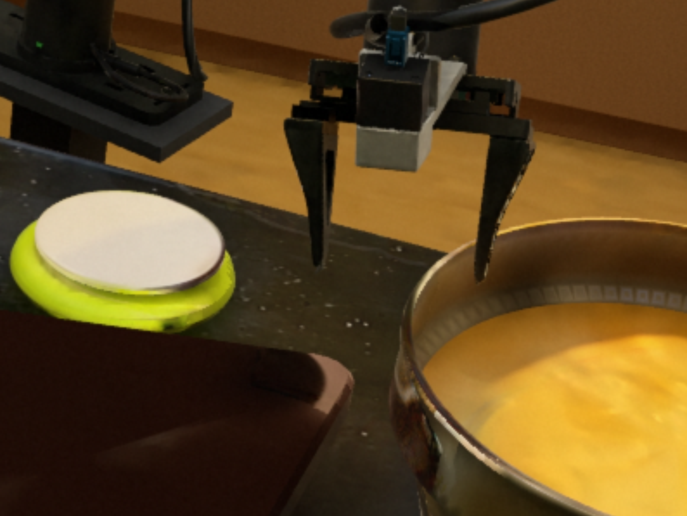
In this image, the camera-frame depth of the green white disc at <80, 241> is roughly 1330 millimetres.
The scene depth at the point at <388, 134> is 980 millimetres.
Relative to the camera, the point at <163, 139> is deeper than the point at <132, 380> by 337 millimetres.
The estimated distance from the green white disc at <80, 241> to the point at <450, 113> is 357 millimetres.
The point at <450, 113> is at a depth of 1048 millimetres.
